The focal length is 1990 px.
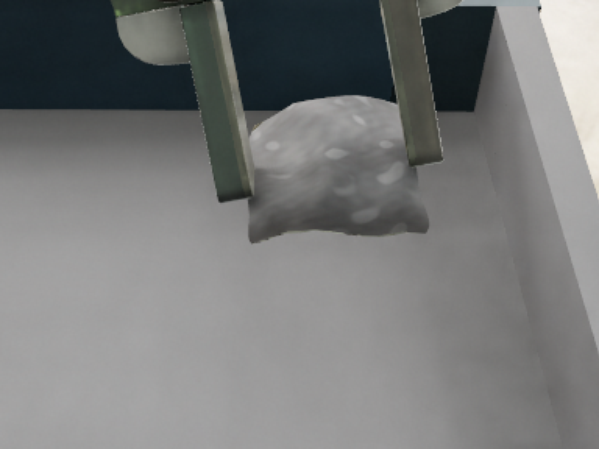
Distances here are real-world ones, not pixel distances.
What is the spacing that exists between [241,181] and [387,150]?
0.032 metres

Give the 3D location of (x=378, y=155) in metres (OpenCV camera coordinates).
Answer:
(0.015, -0.014, 0.387)

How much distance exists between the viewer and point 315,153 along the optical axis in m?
0.391

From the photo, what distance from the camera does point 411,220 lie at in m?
0.362

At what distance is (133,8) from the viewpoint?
37.4cm

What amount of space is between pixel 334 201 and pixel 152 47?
4.6cm

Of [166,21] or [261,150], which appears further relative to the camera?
[261,150]

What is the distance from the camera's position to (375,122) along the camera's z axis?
1.318 ft

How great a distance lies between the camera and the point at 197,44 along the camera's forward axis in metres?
0.372

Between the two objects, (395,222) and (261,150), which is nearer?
(395,222)

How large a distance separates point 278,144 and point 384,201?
0.041 metres

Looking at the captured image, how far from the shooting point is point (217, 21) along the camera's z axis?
0.372m

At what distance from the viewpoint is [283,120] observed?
412 mm

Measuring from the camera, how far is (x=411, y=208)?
0.366m

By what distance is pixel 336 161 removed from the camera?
1.261 feet

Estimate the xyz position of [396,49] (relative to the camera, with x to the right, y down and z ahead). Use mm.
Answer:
(18, -33, 371)

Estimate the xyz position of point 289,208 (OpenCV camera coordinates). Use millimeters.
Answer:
(-2, -3, 370)

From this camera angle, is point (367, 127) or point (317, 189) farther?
point (367, 127)
